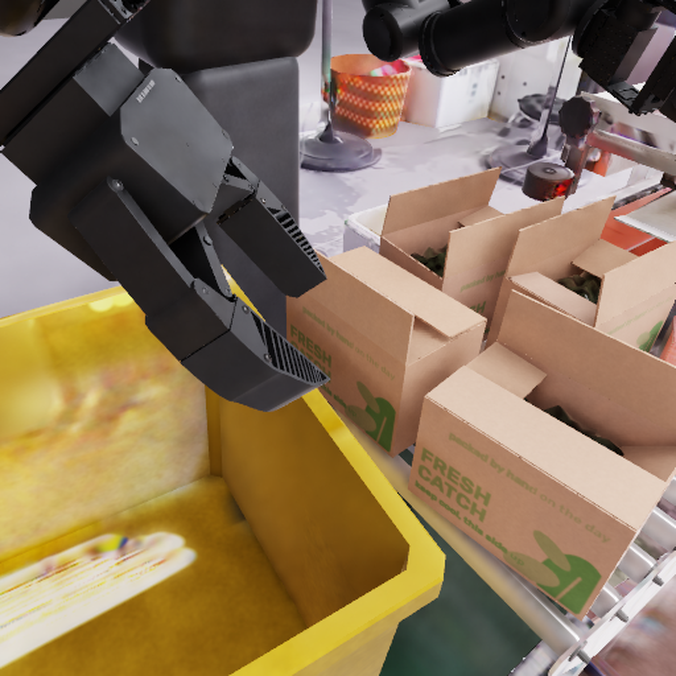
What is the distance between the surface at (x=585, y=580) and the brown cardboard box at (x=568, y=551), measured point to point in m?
The straight-line distance between the surface at (x=585, y=580) and the brown cardboard box at (x=568, y=551) is 0.025 metres.
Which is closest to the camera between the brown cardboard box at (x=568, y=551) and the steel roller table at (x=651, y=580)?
Out of the brown cardboard box at (x=568, y=551) and the steel roller table at (x=651, y=580), closest to the camera is the brown cardboard box.
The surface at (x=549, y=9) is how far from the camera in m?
Seen from the camera, the surface at (x=549, y=9) lies at a depth of 0.630 metres.
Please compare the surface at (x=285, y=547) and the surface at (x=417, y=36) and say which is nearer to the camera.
Between the surface at (x=285, y=547) and the surface at (x=417, y=36), the one more in the foreground is the surface at (x=285, y=547).
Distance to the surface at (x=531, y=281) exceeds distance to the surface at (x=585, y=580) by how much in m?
With the surface at (x=585, y=580) set to zero depth, the surface at (x=531, y=281) sits at 0.192 metres.
